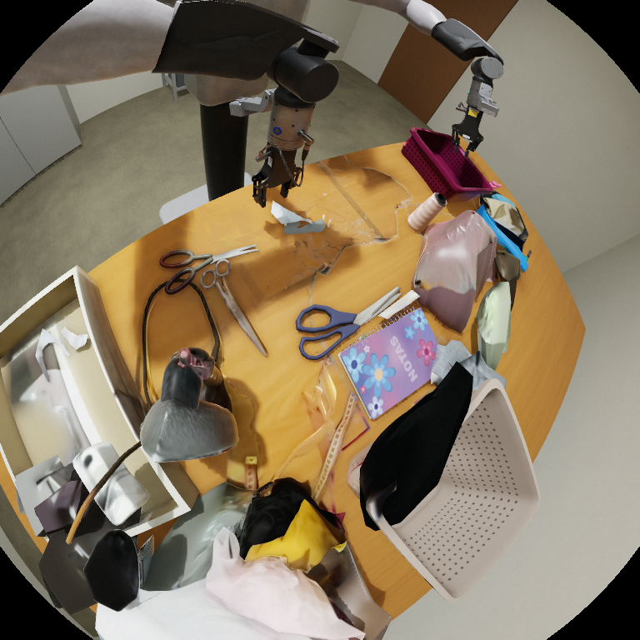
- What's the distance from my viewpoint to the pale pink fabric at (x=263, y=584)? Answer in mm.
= 186
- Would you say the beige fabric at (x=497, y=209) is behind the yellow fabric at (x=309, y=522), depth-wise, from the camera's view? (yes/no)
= Yes
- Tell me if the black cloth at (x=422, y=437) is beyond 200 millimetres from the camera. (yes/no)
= Yes
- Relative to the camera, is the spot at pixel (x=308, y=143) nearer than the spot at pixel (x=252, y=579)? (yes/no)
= No
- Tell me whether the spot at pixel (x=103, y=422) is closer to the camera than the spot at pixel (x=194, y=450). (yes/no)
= No
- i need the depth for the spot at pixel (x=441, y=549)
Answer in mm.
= 309
